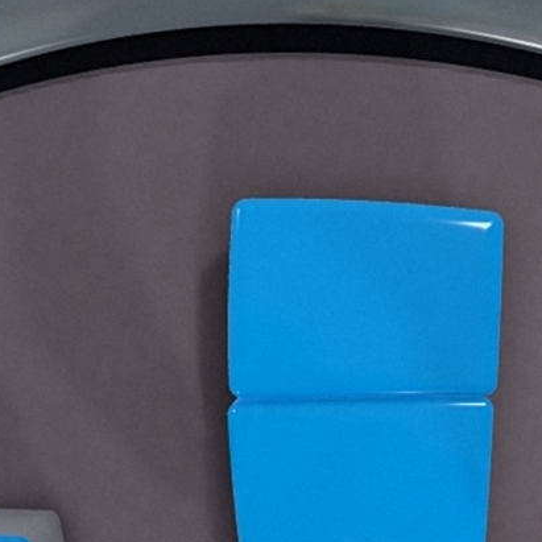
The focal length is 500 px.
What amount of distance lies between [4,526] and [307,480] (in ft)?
0.27

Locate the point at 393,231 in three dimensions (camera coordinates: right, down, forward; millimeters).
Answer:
(22, -7, 89)

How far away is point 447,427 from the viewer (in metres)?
0.09

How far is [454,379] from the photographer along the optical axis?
85 mm

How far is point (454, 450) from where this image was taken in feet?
0.28

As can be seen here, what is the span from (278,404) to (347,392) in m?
0.01

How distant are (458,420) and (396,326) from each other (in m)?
0.02

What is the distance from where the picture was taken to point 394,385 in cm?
8.6

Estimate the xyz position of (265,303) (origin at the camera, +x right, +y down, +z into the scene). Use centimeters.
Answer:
(-0.1, 0.6, 8.9)

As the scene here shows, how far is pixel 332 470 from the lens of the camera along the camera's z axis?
8.5 cm

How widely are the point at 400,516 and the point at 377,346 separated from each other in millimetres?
33

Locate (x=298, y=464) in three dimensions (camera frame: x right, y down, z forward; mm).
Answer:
(4, 35, 86)

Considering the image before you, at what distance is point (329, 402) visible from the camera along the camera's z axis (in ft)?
0.29

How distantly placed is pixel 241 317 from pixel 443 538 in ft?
0.19

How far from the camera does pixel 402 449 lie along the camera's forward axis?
85 mm

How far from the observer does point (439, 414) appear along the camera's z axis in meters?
0.09

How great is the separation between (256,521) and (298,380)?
0.03 m

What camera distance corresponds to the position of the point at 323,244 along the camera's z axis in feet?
0.29
